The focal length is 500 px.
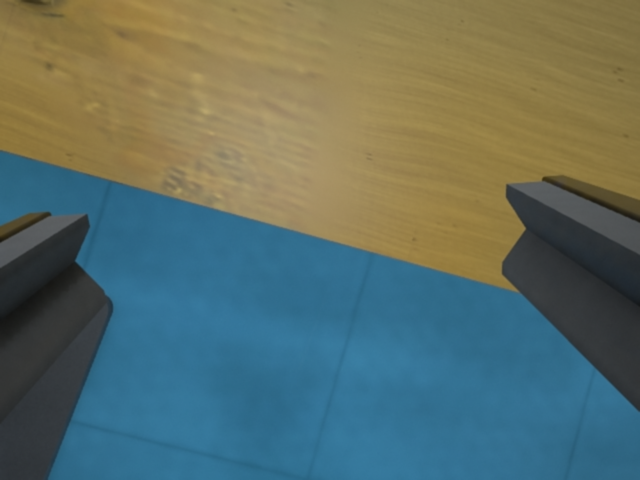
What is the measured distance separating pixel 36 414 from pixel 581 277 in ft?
3.426

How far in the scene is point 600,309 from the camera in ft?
0.238

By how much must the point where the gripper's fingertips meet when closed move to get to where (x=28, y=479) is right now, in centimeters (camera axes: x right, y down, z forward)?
(-52.5, 43.9, 78.5)

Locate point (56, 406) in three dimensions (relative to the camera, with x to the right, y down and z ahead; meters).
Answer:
(-0.482, 0.305, 0.909)

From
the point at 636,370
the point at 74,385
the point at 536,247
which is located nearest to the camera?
the point at 636,370

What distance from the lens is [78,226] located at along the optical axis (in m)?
0.093

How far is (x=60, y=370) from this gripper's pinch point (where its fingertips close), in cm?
95.5

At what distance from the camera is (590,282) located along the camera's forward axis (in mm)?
77

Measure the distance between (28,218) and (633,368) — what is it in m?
0.101

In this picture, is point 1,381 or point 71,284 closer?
point 1,381

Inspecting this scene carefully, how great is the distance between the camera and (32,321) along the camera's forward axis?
0.266 feet

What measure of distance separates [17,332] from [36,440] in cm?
101.4

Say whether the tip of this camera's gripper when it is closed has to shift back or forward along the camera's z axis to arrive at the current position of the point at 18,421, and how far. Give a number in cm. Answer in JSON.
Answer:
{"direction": "forward", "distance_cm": 78.5}

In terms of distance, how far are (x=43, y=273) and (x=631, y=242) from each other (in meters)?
0.089

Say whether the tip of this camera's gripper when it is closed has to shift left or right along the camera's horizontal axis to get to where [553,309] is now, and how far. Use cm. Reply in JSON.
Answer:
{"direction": "right", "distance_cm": 4.3}

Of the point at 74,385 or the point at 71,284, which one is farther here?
the point at 74,385

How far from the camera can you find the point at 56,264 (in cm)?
8.9

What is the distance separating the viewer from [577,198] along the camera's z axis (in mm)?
84

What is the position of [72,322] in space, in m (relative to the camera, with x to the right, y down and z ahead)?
(-0.044, 0.015, 0.089)

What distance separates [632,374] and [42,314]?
0.089 metres

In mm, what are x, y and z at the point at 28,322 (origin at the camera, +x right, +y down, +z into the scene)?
(-47, 13, 80)

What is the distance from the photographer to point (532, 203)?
0.087 m

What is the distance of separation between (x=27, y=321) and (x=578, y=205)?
9.1 cm

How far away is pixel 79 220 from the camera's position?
0.094 metres

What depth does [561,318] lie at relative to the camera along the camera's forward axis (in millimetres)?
79

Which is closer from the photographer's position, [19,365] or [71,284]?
[19,365]

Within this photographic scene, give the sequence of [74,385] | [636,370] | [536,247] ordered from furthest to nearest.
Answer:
[74,385] > [536,247] > [636,370]
